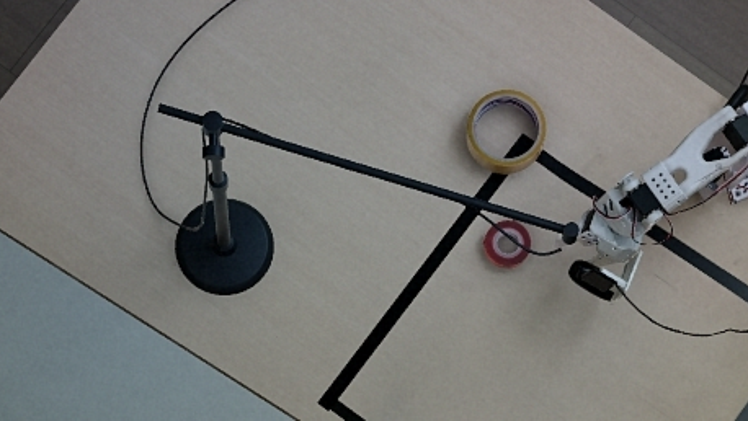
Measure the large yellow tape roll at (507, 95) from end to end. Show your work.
Actual span: about 10.2 cm
Endpoints: (507, 90), (507, 174)
Span in the image = 174 - 90 = 84 px
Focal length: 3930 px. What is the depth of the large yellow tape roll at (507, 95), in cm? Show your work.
Distance from the camera = focal length * actual span / span in the image = 3930 * 10.2 / 84 = 477.2 cm
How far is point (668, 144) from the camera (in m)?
4.781
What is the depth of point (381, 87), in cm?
480.2
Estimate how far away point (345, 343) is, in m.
4.726
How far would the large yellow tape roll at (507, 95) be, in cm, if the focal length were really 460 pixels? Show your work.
Distance from the camera = focal length * actual span / span in the image = 460 * 10.2 / 84 = 55.9 cm
